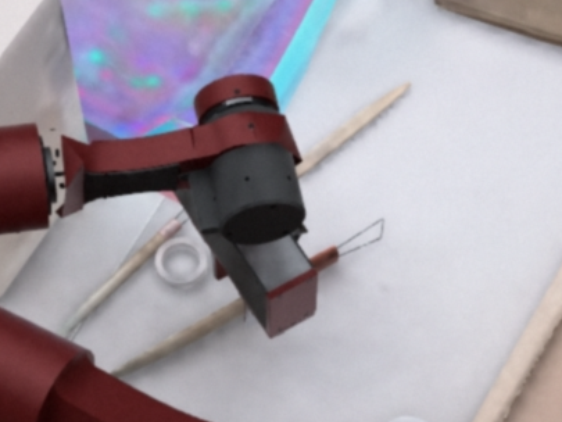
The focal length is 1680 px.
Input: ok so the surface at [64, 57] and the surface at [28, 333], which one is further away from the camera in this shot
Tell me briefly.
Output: My answer is the surface at [64, 57].
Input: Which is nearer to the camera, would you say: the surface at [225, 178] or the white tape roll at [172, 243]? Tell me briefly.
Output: The surface at [225, 178] is closer.
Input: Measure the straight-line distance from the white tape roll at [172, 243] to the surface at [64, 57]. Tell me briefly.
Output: Roughly 0.21 m in a straight line.
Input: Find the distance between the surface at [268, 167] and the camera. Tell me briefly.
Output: It's 1.11 m away.
